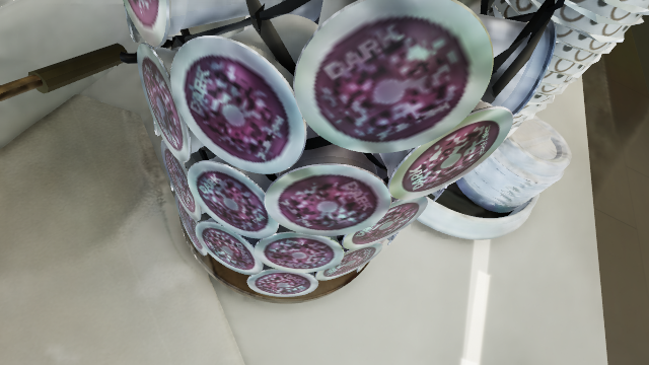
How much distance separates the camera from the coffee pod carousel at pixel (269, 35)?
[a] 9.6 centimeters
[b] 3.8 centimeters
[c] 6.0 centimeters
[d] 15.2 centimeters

[a] 9.6 centimeters

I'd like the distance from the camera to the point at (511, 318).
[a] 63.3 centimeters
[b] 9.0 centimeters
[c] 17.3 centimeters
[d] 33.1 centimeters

[d] 33.1 centimeters

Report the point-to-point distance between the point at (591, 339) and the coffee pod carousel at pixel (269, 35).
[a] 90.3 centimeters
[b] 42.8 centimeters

[b] 42.8 centimeters

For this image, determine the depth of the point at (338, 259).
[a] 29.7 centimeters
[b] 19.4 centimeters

[b] 19.4 centimeters

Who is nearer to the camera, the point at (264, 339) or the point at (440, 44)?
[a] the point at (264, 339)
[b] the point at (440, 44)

[b] the point at (440, 44)

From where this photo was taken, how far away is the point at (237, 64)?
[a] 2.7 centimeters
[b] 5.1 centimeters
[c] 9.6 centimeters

[c] 9.6 centimeters

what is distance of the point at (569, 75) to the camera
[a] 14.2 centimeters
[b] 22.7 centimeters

[b] 22.7 centimeters

